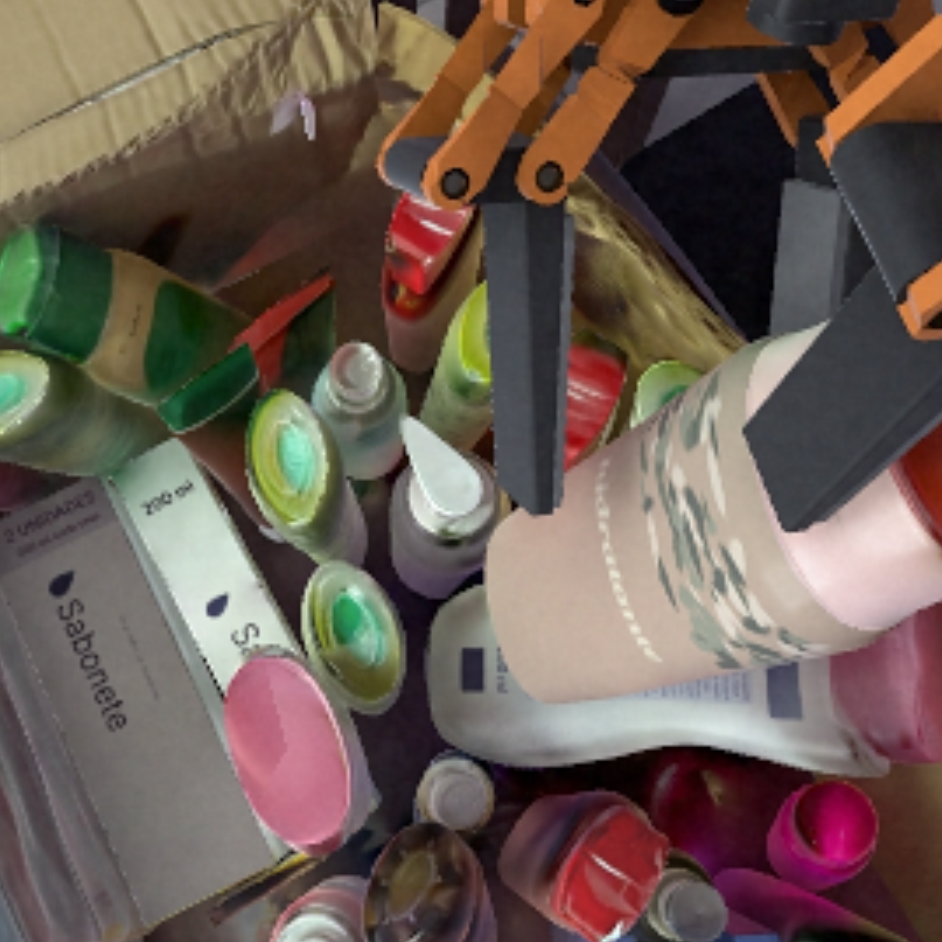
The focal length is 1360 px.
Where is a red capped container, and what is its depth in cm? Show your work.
Position in the image: (583, 866)
Edge pixels: (546, 917), (625, 799)
Size in pixels = sqrt((625 - 546)**2 + (917 - 799)**2) = 142 px
True size ~ 4.9 cm
Depth = focal length * true size / size in pixels = 1360 * 4.9 / 142 = 46.9 cm
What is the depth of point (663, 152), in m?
1.344
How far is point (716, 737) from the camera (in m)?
0.437
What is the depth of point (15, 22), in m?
0.511
